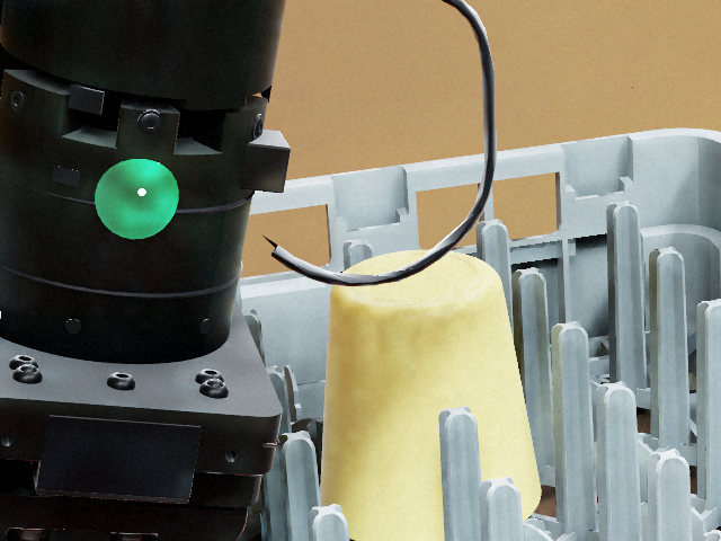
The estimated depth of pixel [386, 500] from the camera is 770 mm.
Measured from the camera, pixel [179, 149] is 467 mm away.
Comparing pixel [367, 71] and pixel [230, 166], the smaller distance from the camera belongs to pixel [230, 166].
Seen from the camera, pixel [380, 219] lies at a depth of 945 mm.
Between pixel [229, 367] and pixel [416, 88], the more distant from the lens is pixel [416, 88].
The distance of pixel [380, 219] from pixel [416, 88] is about 162 mm.
